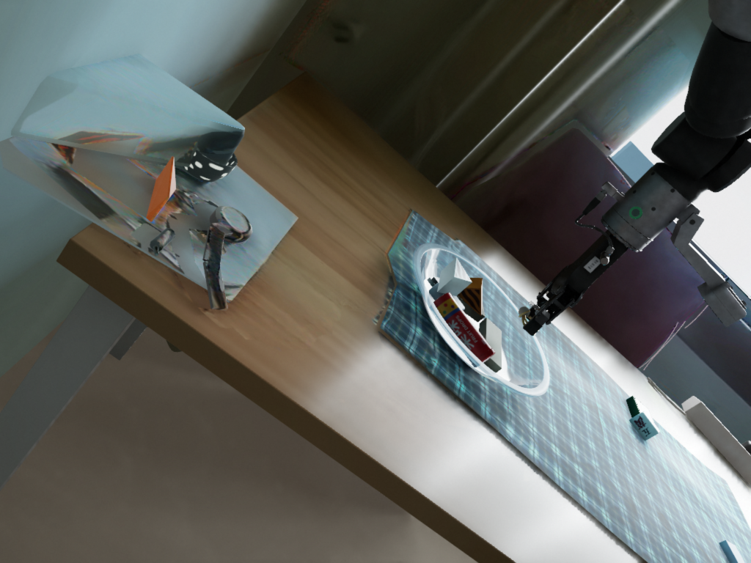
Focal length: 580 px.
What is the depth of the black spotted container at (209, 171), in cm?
52.6
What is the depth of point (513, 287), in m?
0.964
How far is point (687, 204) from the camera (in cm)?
61.5
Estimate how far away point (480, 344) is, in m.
0.658
